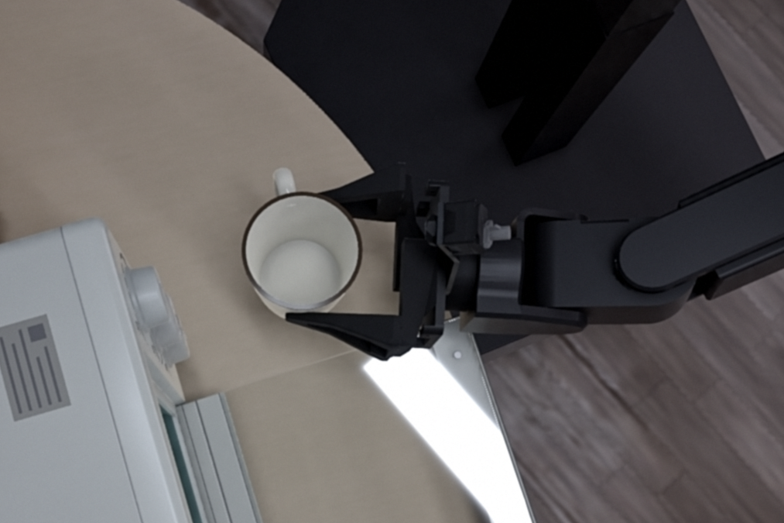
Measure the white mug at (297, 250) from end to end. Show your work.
Actual size: about 8.0 cm
Endpoints: (263, 302), (332, 199)
Size in the image = sqrt((332 - 263)^2 + (302 - 199)^2) = 124 px
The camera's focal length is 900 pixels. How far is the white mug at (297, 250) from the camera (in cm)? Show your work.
Distance from the camera = focal length * actual size / size in the image = 900 * 8.0 / 124 = 58.1 cm
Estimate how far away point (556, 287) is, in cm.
57.5
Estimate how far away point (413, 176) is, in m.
1.276
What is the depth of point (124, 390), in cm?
44.4
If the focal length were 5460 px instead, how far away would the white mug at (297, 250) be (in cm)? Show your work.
Distance from the camera = focal length * actual size / size in the image = 5460 * 8.0 / 124 = 352.3 cm
